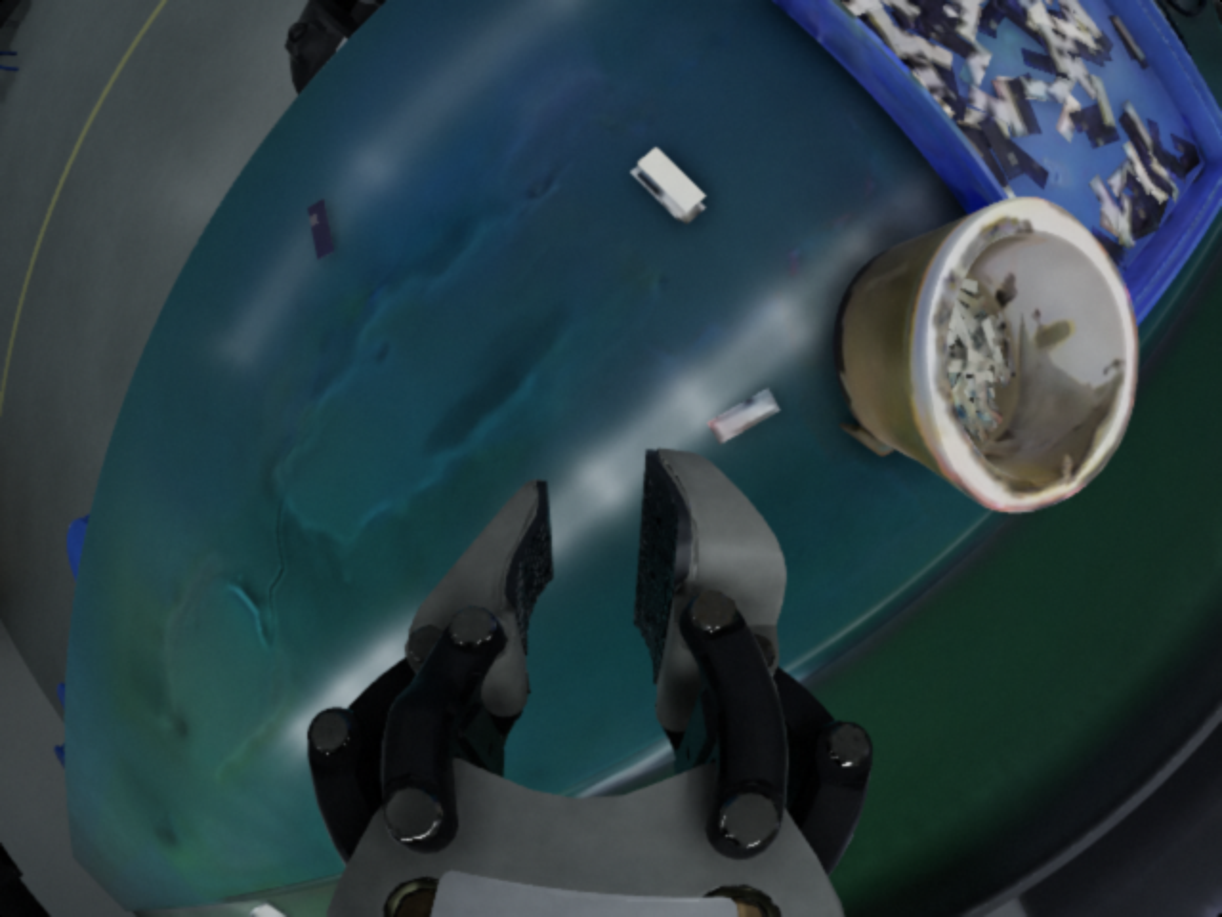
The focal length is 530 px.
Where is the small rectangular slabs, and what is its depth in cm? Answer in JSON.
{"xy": [1138, 186], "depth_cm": 16.6}
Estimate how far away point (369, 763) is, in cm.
7.0
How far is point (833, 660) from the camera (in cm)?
26.5
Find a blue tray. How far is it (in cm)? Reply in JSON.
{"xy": [1075, 191], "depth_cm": 17.9}
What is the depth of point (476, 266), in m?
0.241
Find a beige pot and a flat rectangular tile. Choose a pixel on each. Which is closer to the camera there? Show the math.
Beige pot: pixel (1056, 283), depth: about 14.7 cm
Flat rectangular tile: pixel (749, 411), depth: about 24.0 cm
Comparison: 14.7 < 24.0
Closer to the camera: beige pot
